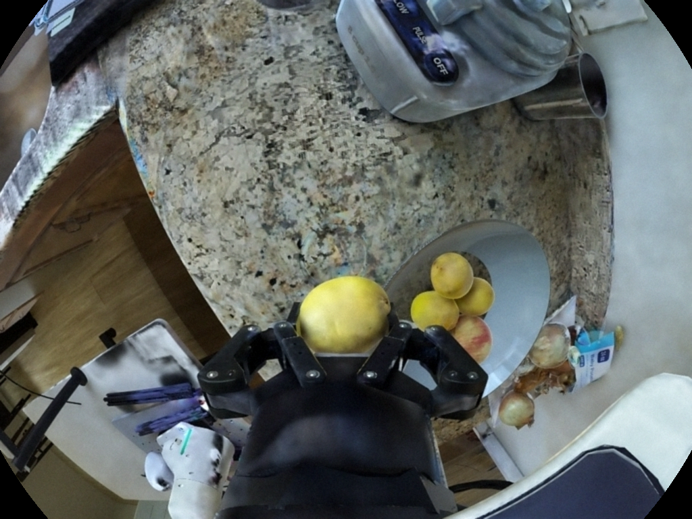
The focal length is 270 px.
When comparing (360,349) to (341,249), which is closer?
(360,349)

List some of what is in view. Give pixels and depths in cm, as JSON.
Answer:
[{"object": "onion", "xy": [522, 414], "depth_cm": 43.1}, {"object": "round yellow fruit", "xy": [450, 282], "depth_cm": 31.4}, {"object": "brown wooden panel", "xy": [116, 184], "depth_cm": 57.3}]

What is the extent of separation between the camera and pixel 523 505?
0.050 feet

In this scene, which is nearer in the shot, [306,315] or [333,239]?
[306,315]

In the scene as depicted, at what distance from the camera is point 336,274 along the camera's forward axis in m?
0.360

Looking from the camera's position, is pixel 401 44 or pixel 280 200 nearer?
pixel 401 44

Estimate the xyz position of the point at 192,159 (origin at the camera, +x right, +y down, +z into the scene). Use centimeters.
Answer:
(-18.8, -12.3, 28.3)

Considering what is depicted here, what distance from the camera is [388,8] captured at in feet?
0.515

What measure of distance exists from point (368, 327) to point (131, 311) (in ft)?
5.409

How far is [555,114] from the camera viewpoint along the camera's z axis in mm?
269

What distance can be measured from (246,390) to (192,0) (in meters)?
0.454

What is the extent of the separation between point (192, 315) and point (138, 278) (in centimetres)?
37.2

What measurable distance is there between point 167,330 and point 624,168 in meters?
0.866

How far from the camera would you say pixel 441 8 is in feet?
0.487

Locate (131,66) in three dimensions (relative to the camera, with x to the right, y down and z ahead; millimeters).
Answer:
(-292, -262, 220)

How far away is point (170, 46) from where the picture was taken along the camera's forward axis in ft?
0.740

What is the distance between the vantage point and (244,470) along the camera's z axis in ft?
0.186

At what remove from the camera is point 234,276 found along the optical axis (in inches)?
13.27
